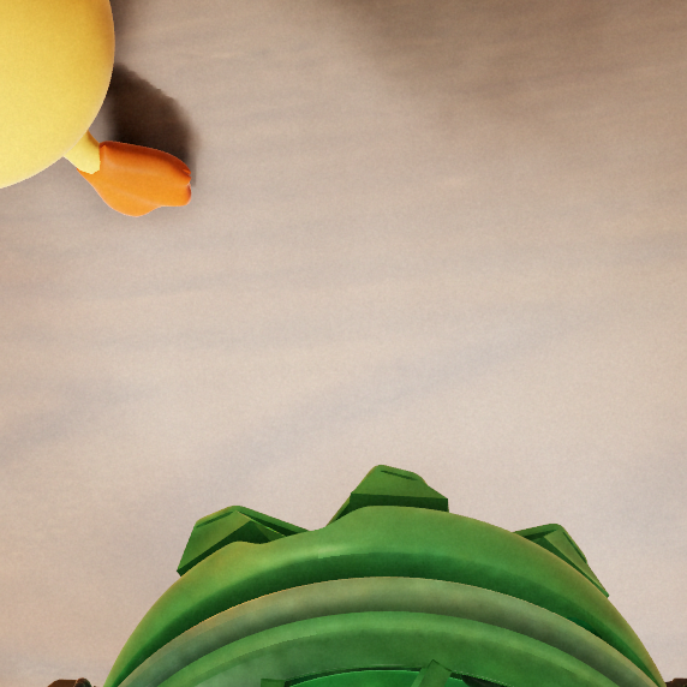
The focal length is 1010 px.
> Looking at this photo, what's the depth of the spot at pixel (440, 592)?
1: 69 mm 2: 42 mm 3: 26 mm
1
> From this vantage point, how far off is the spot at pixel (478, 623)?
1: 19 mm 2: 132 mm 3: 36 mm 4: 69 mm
4
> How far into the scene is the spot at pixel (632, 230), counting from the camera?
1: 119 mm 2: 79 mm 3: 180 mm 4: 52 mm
3
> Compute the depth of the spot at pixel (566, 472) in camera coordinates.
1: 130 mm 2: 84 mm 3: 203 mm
3
